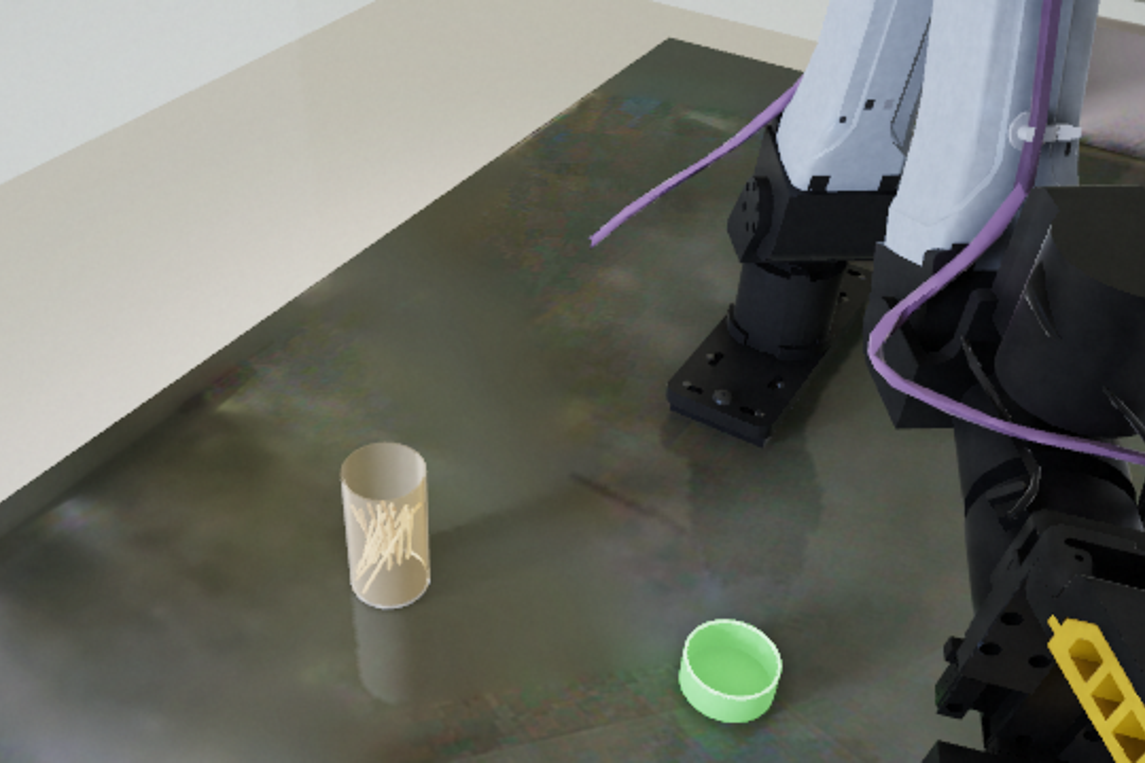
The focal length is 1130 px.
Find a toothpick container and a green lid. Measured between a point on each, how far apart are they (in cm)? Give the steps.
Toothpick container: at (386, 562), depth ≈ 56.4 cm
Green lid: at (747, 662), depth ≈ 56.3 cm
Difference in the image plane ≈ 18.6 cm
Depth difference = 56.4 − 56.3 = 0.1 cm
Straight-line distance = √(difference in the image plane² + depth difference²) = √(18.6² + 0.1²) = 18.6 cm
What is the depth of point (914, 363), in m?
0.44
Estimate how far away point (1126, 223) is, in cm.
37.2
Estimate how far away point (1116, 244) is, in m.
0.36
